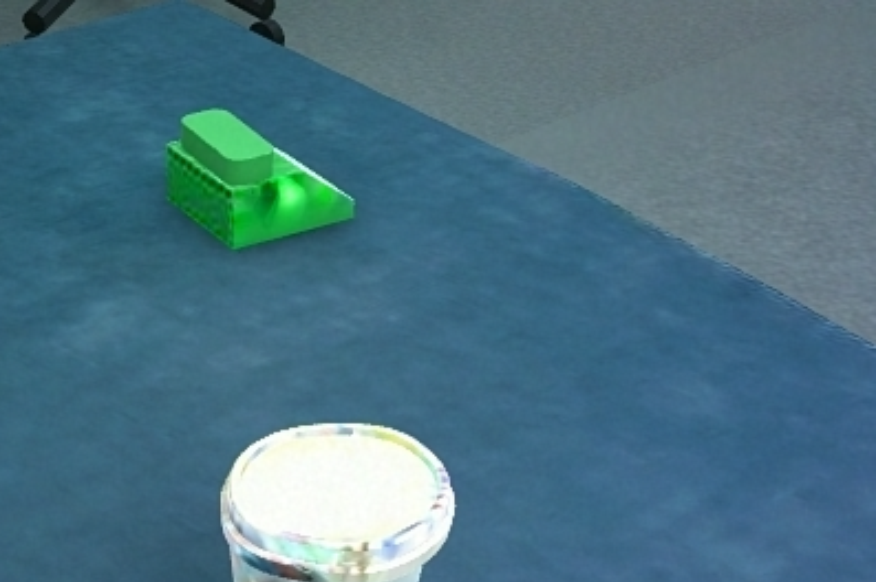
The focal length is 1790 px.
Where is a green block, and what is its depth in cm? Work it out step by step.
Position in the image: (259, 188)
Edge pixels: (175, 141), (303, 231)
Apparent span = sqrt((303 - 175)**2 + (231 - 141)**2) = 156 px
Real span ~ 8.4 cm
Distance = focal length * real span / apparent span = 1790 * 8.4 / 156 = 96.4 cm
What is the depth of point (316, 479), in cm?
61.3
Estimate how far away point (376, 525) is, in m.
0.593
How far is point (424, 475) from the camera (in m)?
0.615
